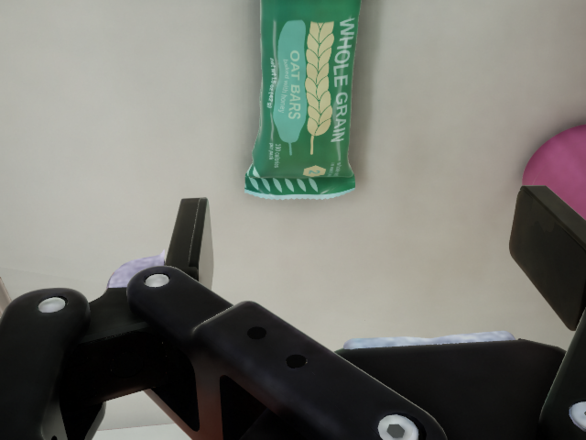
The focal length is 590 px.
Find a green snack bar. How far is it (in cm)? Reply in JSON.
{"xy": [298, 49], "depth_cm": 23.8}
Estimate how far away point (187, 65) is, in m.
0.263
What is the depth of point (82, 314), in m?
0.104
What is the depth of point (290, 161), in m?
0.278
